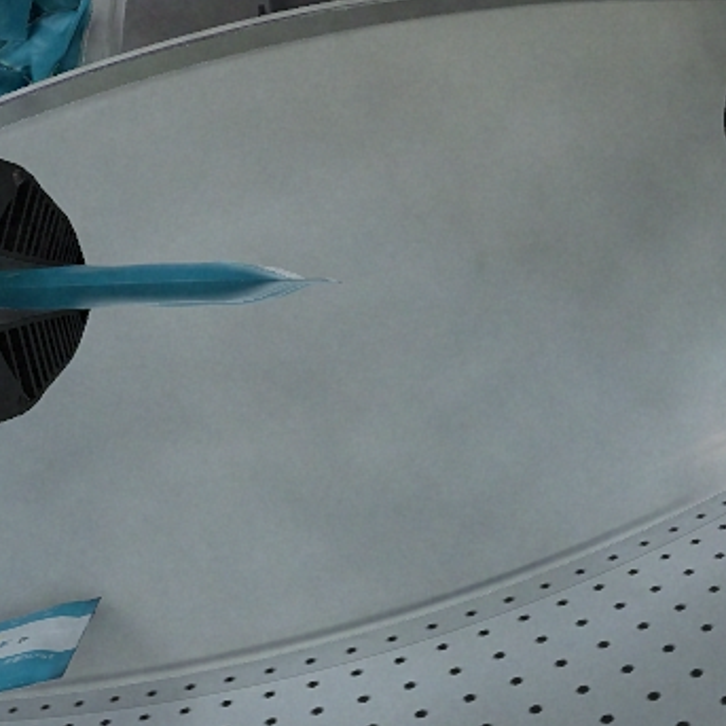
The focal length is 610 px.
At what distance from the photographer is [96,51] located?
1.448 ft

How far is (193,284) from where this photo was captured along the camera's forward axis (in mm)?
134

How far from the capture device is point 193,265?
138mm

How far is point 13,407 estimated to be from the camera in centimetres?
12.8

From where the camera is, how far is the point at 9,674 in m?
0.232

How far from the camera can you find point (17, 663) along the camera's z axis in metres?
0.241
